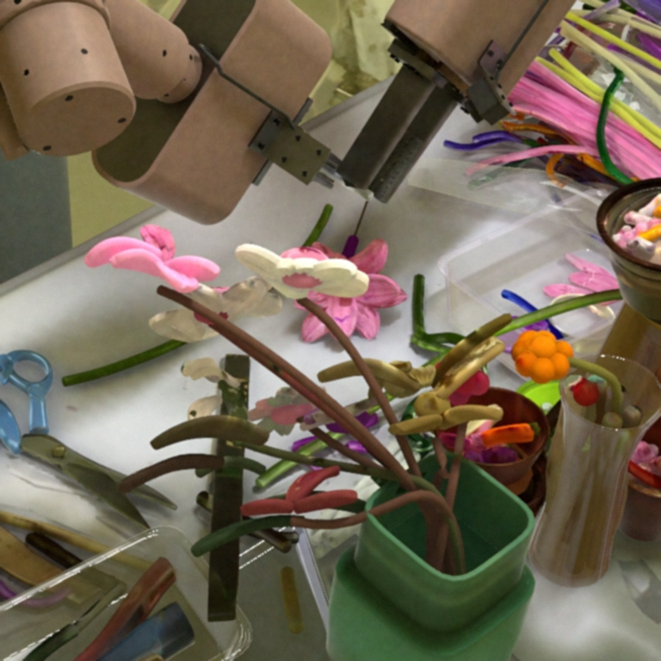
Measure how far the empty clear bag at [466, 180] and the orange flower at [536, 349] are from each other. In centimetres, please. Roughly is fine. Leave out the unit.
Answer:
40
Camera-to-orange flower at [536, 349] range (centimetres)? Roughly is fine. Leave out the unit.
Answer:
91
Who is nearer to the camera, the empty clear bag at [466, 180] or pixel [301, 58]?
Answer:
pixel [301, 58]
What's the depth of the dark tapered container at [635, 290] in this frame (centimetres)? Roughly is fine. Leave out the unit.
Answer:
100
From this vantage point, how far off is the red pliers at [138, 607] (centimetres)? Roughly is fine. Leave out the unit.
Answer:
94
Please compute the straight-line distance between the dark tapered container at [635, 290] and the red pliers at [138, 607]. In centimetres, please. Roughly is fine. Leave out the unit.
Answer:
37
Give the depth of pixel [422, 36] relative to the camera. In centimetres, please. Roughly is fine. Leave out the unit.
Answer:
101
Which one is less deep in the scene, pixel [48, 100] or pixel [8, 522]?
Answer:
pixel [48, 100]
